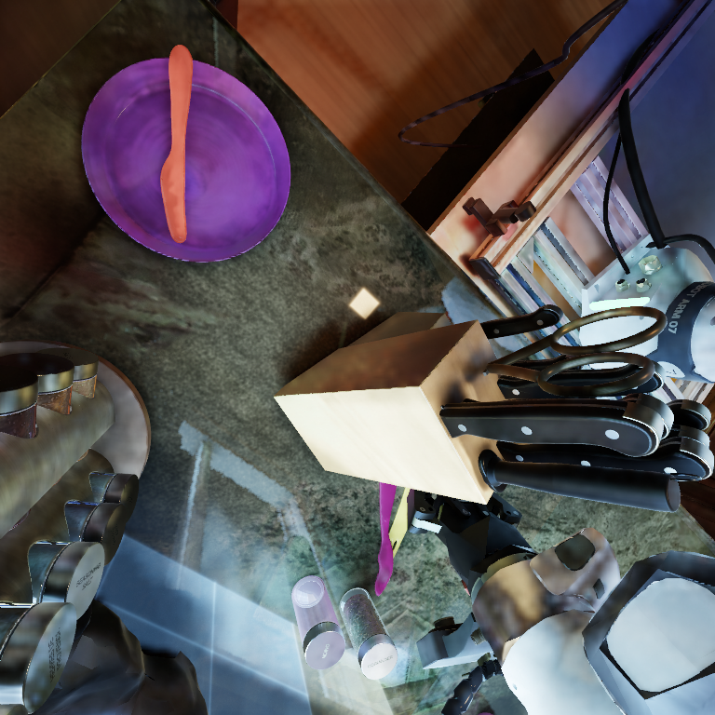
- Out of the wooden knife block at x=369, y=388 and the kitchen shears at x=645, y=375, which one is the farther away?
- the wooden knife block
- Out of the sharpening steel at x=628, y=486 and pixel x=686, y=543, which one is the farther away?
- pixel x=686, y=543
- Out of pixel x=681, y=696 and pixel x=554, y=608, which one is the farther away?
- pixel x=554, y=608
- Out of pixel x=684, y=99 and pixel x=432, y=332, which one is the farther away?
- pixel x=684, y=99
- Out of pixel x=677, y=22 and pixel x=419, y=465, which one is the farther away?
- pixel x=677, y=22
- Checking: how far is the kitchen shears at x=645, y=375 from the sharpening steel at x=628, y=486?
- 6 centimeters
